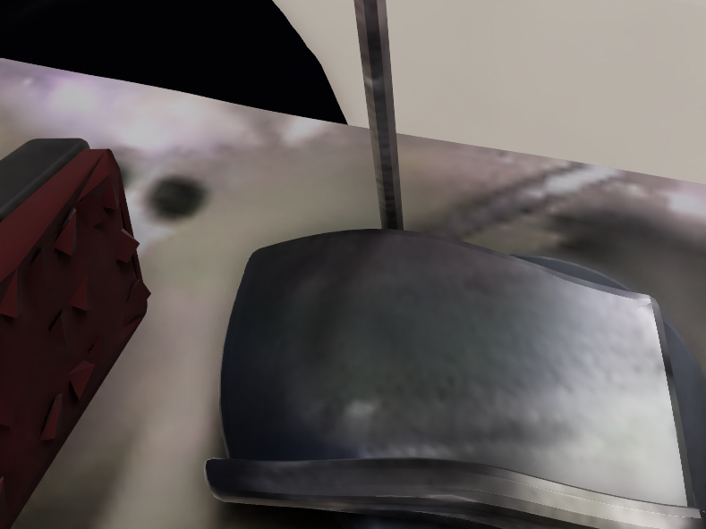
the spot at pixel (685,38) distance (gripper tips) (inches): 15
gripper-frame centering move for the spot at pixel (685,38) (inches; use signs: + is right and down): 5, 3
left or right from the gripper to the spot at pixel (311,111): left
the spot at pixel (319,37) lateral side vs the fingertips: left
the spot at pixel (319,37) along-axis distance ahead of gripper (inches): 14
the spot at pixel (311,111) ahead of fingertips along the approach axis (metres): 0.30
